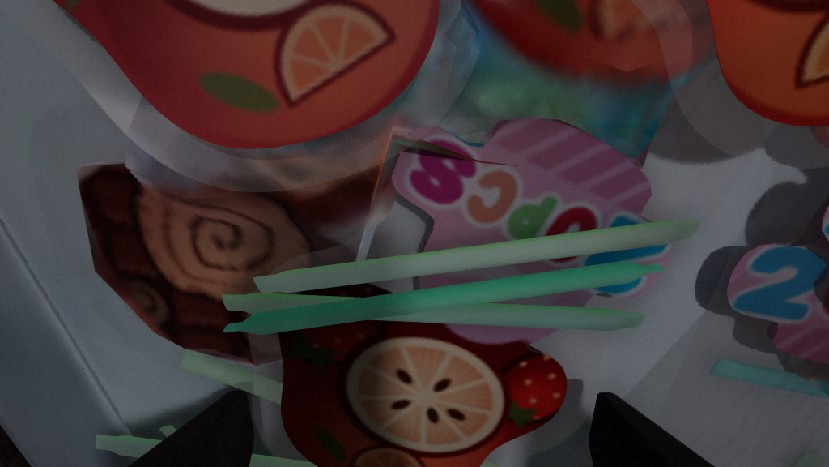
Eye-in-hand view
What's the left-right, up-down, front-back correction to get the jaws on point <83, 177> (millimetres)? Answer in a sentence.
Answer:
Travel 61 mm to the left, 48 mm up and 9 mm forward.
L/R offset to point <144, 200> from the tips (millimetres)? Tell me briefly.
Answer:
For point <144, 200>: 51 mm to the left.
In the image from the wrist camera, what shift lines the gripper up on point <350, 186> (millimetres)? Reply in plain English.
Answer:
13 mm to the left and 46 mm up to line up with point <350, 186>.
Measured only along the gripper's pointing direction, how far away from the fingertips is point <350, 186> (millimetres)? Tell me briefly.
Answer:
About 10 mm along the axis.
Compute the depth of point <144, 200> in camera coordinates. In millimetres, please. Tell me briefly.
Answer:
About 97 mm.
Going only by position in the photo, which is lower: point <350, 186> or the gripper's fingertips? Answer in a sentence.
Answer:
In the photo, the gripper's fingertips appear lower than point <350, 186>.
